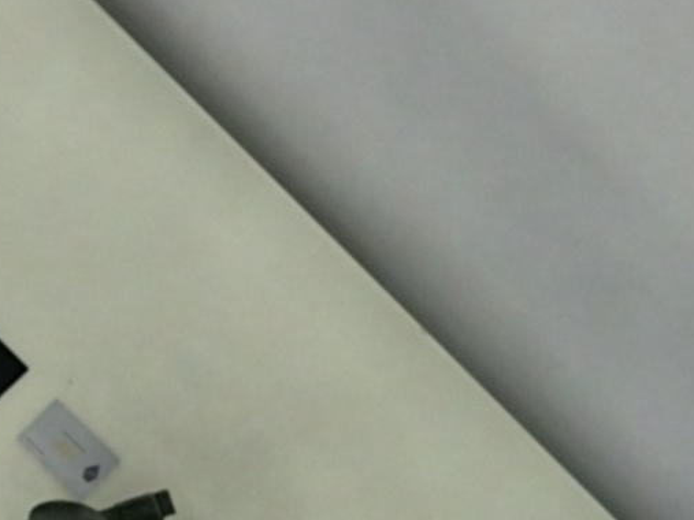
I'm wondering whether the white card at pixel 80,474 is less wide than 2cm. Nope
What is the longest dimension of the white card at pixel 80,474? Report lengths in cm. Probably 8.6cm.
Depth reading at the white card at pixel 80,474? Report lengths in cm. Its depth is about 116.0cm.
